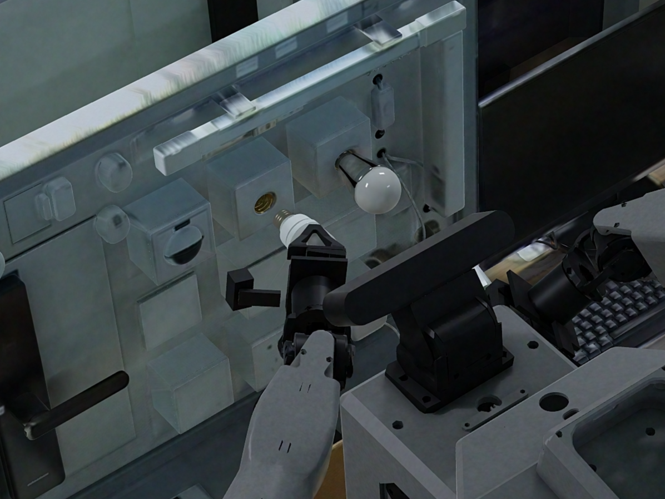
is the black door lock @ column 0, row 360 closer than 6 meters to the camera Yes.
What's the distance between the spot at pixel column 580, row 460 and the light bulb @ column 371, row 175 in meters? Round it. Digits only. 1.1
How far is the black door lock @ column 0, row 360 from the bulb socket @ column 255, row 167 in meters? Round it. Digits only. 0.4
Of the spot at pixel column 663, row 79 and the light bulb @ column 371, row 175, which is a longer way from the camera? spot at pixel column 663, row 79
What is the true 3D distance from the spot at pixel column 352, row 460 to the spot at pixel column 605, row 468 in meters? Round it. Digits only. 0.3
